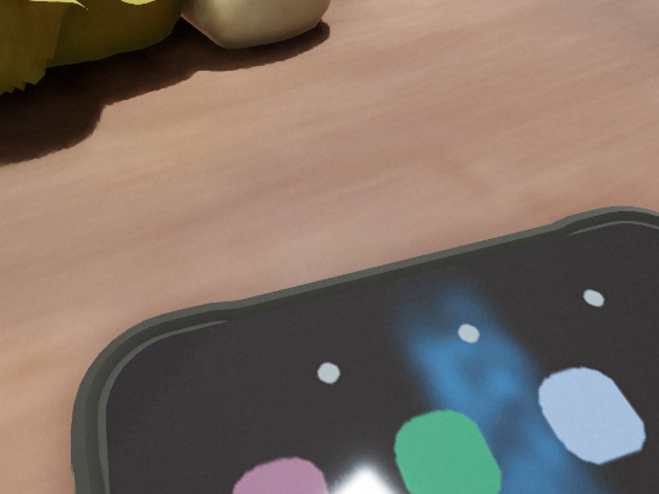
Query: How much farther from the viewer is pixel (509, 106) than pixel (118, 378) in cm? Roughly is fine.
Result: 5
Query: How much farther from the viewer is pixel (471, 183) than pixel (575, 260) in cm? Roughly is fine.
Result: 2
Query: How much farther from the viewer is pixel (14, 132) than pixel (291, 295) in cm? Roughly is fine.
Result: 3
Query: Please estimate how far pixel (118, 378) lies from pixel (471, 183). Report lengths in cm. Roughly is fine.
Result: 7
